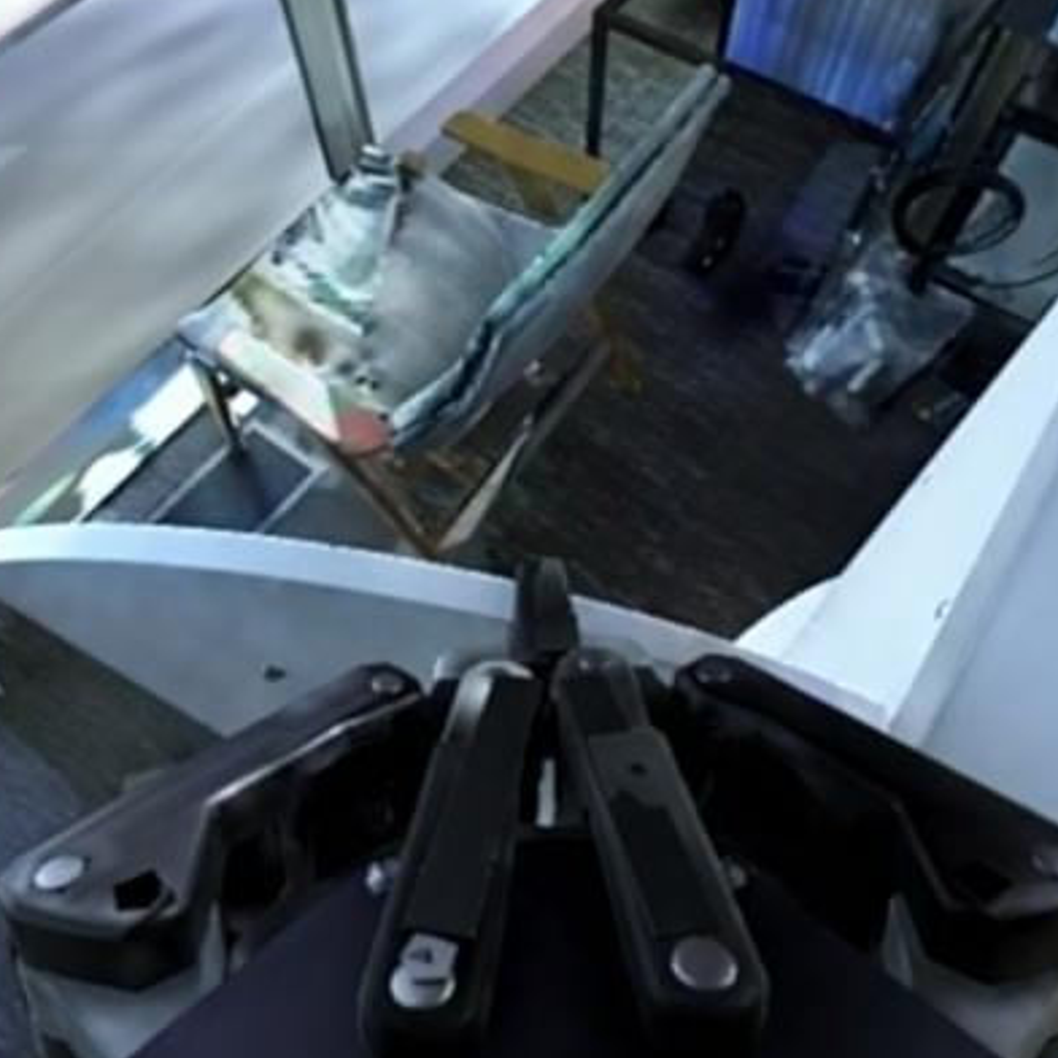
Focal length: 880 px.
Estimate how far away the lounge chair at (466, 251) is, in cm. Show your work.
True size: about 69.4 cm
Edges: (367, 146), (587, 379)
Size in pixels = sqrt((587 - 367)^2 + (379 - 146)^2) = 320 px
Depth = focal length * true size / size in pixels = 880 * 69.4 / 320 = 190.9 cm
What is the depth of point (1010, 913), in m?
0.091
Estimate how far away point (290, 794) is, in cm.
11.5
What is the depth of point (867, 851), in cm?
12.5
